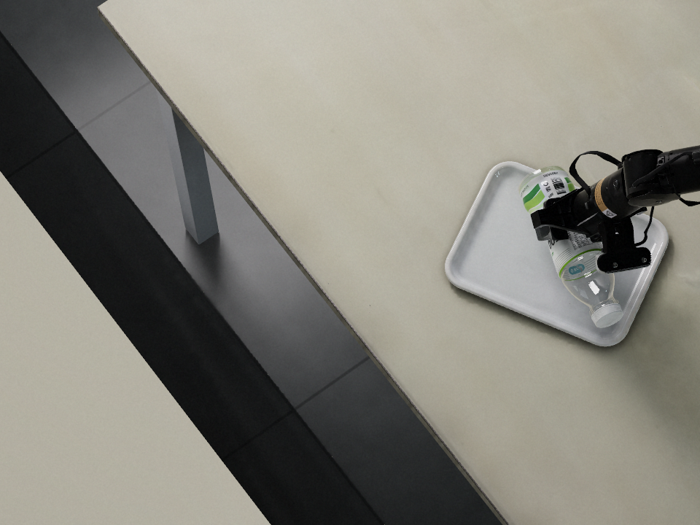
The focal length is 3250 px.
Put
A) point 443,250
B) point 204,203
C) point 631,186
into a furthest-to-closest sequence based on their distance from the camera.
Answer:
1. point 204,203
2. point 443,250
3. point 631,186

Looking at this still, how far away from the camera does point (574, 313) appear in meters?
4.304

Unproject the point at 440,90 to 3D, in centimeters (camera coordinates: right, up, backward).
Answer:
(12.4, 23.5, -444.0)

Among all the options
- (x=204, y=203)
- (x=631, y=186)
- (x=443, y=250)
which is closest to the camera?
(x=631, y=186)

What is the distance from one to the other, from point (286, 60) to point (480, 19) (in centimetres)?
27.3

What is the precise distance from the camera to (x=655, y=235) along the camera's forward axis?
4.341 m

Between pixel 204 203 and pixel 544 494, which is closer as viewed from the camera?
pixel 544 494

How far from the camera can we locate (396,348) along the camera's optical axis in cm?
429.8

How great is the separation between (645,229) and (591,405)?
246mm

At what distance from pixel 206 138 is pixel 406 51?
30.1cm

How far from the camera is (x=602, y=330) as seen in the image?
14.087ft

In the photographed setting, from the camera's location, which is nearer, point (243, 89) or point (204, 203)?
point (243, 89)

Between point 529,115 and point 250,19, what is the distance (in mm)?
411

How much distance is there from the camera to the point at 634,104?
4.421m

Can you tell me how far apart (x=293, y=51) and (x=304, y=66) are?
1.10 inches

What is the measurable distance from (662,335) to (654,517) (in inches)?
9.95

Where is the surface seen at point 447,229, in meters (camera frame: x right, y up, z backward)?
(0.131, 0.044, -4.361)

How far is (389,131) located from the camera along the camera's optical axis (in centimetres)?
441.9

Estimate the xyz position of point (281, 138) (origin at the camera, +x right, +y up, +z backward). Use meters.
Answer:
(-0.094, 0.168, -4.420)

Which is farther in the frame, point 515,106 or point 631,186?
point 515,106

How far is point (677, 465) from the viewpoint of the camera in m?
4.222

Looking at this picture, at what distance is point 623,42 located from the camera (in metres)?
4.458

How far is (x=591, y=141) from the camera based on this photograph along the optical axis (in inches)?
173.33
